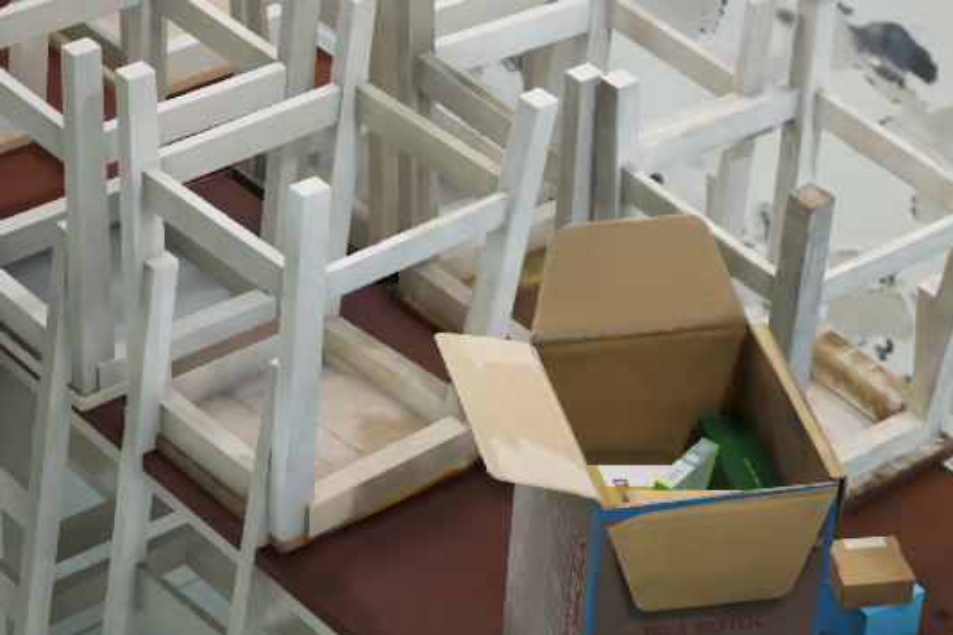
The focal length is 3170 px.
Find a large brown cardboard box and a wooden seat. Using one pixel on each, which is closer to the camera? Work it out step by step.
Large brown cardboard box: pixel (678, 321), depth: about 340.7 cm
Wooden seat: pixel (344, 430), depth: about 389.4 cm
Compare the depths: 340.7 < 389.4
Closer to the camera: large brown cardboard box
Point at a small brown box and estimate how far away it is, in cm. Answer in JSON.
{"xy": [871, 560], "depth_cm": 360.7}
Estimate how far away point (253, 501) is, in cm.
370.2
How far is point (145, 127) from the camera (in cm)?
364.4
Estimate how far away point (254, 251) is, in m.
3.553
